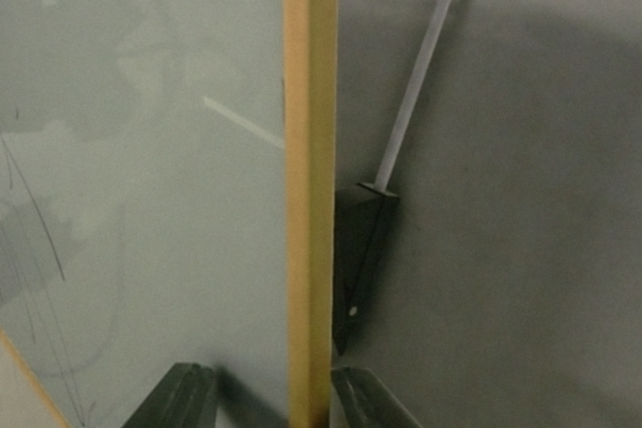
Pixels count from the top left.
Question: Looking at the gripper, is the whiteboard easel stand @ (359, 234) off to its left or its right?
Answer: Right.

